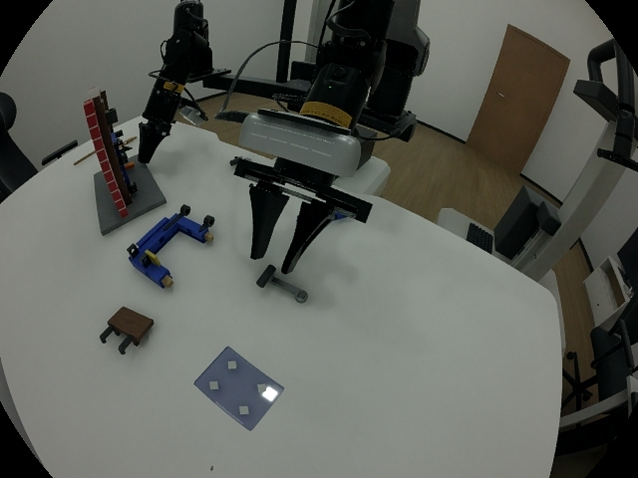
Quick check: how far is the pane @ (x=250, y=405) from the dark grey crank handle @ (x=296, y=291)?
125 mm.
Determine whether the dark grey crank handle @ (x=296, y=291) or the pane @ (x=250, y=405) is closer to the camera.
The pane.
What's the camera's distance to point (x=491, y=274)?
318 mm.
